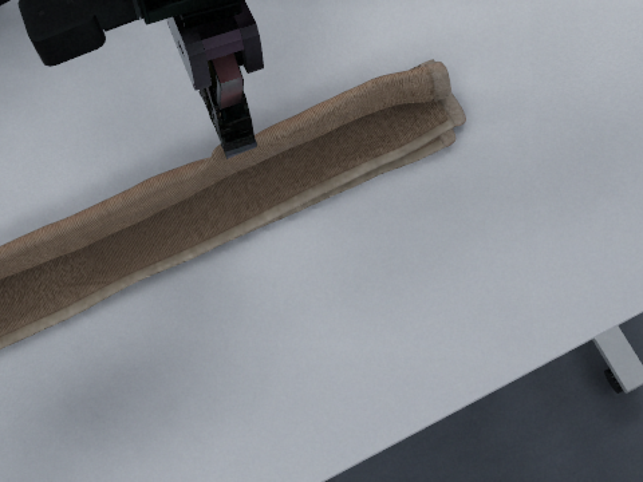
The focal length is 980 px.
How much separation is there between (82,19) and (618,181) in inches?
19.62

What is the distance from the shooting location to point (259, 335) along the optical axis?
35.12 inches

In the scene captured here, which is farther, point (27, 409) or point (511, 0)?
point (511, 0)

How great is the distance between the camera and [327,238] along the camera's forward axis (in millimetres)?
913

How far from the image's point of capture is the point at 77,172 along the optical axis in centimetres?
97.1

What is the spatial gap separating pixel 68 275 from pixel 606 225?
0.496m

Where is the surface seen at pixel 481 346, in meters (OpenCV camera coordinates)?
(0.140, 0.092, 0.862)

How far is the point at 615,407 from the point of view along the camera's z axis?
1.607 m

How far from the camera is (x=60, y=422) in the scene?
0.891m

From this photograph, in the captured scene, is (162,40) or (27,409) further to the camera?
(162,40)

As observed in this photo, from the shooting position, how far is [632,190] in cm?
88.9

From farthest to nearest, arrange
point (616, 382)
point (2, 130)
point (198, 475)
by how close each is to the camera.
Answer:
1. point (616, 382)
2. point (2, 130)
3. point (198, 475)

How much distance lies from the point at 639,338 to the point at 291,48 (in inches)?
36.51

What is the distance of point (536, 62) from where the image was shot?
3.089ft

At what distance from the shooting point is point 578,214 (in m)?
0.888

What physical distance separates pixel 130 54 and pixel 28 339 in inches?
12.14

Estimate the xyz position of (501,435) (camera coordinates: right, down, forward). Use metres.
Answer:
(0.294, 0.318, 1.615)
